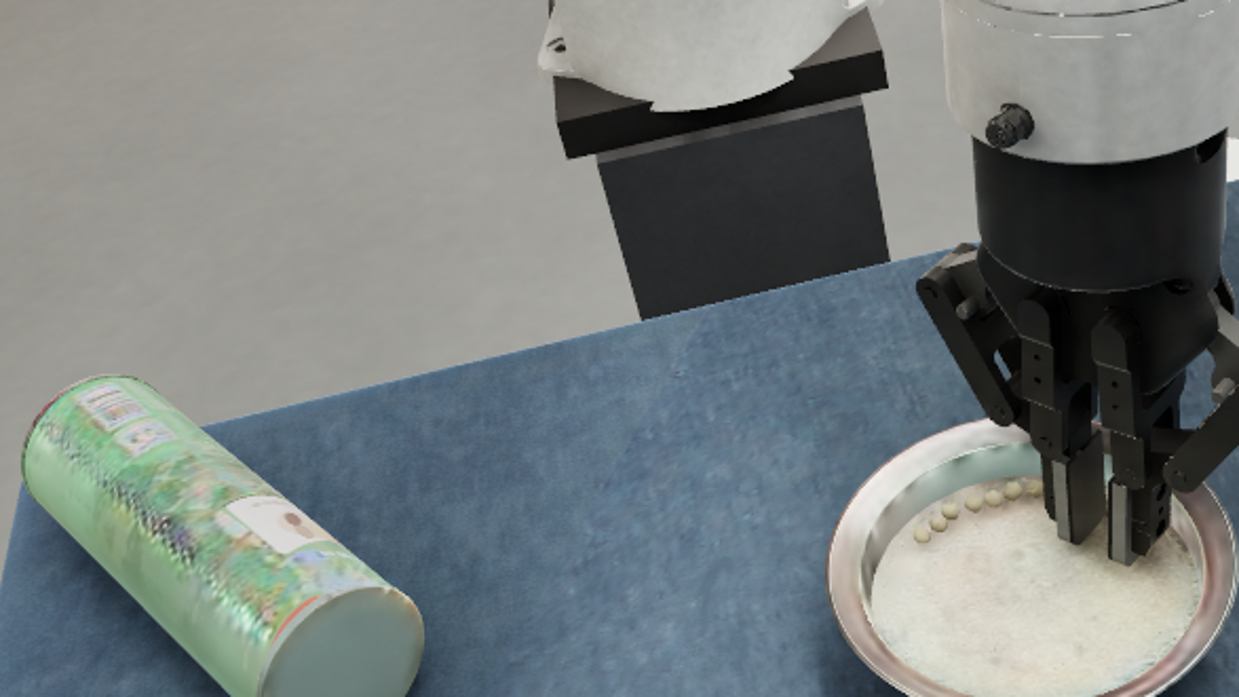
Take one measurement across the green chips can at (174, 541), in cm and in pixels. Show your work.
True span ≈ 6.3 cm
Opposite edges: (129, 592), (243, 464)
Span in pixels = √((243 - 129)² + (592 - 464)²) = 171 px
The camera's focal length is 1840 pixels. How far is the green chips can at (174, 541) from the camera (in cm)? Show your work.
Depth = focal length × true span / span in pixels = 1840 × 6.3 / 171 = 67.8 cm
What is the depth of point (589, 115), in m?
0.940
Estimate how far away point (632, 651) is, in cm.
67.9
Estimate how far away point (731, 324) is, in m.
0.819
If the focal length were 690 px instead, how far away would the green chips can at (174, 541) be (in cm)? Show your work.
Depth = focal length × true span / span in pixels = 690 × 6.3 / 171 = 25.4 cm
